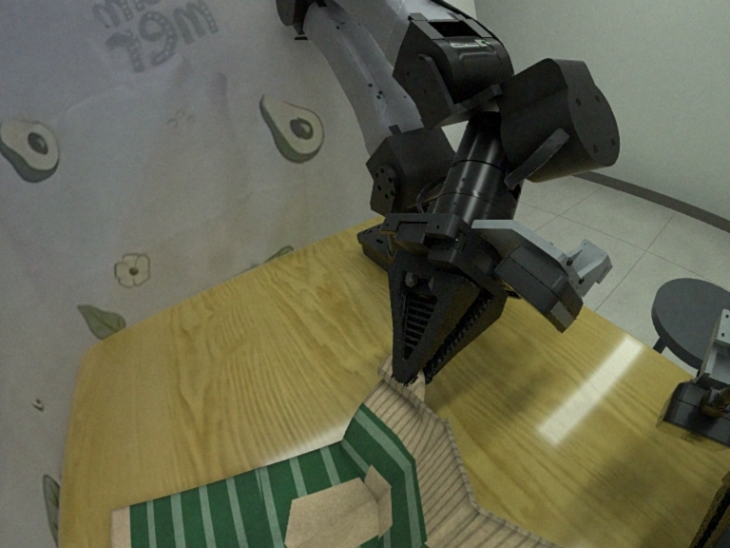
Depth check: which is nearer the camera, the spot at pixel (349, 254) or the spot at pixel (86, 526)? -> spot at pixel (86, 526)
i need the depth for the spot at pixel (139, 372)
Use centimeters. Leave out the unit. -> 37
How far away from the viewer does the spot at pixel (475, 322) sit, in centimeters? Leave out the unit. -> 22
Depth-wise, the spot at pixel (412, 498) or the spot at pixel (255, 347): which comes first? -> spot at pixel (412, 498)
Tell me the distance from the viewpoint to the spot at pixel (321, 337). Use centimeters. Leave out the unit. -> 38
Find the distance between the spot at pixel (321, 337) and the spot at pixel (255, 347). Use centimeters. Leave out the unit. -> 8
